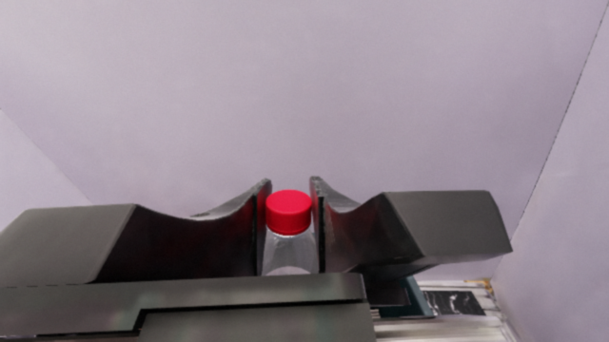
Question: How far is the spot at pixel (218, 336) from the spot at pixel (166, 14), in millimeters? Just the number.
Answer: 480

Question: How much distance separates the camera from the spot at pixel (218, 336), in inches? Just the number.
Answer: 0.9

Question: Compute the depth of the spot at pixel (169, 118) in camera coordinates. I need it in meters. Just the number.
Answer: 0.415

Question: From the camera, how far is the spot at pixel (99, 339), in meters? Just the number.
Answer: 0.027

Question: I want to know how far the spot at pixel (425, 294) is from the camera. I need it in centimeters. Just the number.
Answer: 53.7

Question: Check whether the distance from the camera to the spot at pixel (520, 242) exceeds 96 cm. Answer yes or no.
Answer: No.

